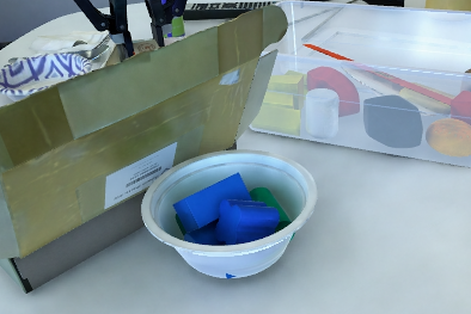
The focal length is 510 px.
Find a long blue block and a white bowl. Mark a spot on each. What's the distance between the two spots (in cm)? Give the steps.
Long blue block: at (196, 215), depth ≈ 44.1 cm
White bowl: at (294, 192), depth ≈ 47.9 cm
Gap across the image ≈ 8.9 cm
Depth gap = 47.9 − 44.1 = 3.8 cm
Total distance = √(gap across the image² + depth gap²) = √(8.9² + 3.8²) = 9.7 cm
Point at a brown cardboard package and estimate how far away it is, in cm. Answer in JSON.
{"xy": [182, 93], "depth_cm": 41.5}
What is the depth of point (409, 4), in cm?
105.4
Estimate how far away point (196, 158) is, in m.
0.507
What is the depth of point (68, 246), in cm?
46.4
